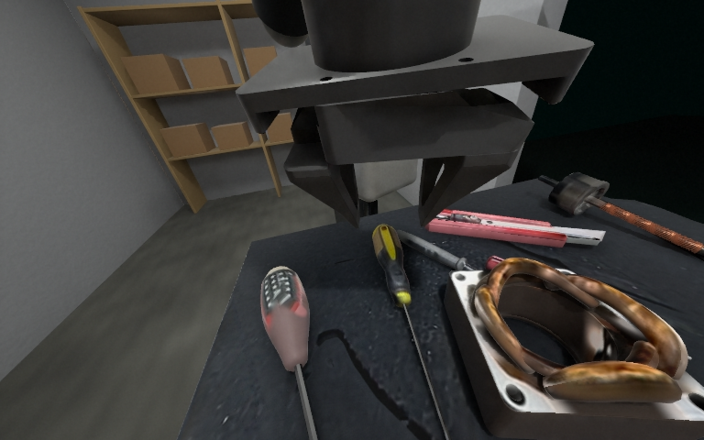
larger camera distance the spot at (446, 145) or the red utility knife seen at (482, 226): the red utility knife seen at (482, 226)
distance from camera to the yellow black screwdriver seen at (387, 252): 19.7 centimetres
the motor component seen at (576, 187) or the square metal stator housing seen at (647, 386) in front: the square metal stator housing
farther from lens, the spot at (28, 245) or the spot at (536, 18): the spot at (28, 245)
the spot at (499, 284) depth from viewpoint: 12.3 centimetres
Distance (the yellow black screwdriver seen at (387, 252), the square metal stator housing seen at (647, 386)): 14.5 centimetres
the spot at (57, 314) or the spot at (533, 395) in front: the spot at (533, 395)
